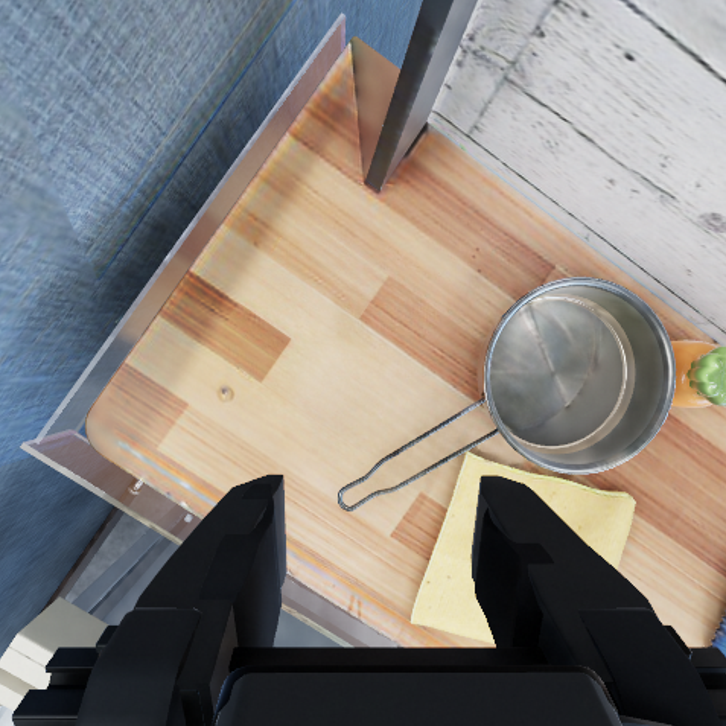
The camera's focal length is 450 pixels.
- How far into the scene is the silver metal pan at (605, 361), counting from the camera?
- Measured from the camera, the silver metal pan at (605, 361) is 26.1 centimetres away.
- I need to know which is nearer the camera, the spot at pixel (414, 656) or the spot at pixel (405, 174).
- Of the two, the spot at pixel (414, 656) and the spot at pixel (405, 174), the one nearest the camera is the spot at pixel (414, 656).
- Depth ordering question: the spot at pixel (344, 580) in front of the spot at pixel (332, 17) relative to the camera?
- yes
- Distance from camera to the spot at pixel (221, 70): does it exceed 40 centimetres?
- no
- is the camera less than 11 centimetres away from the spot at pixel (676, 451)
- no
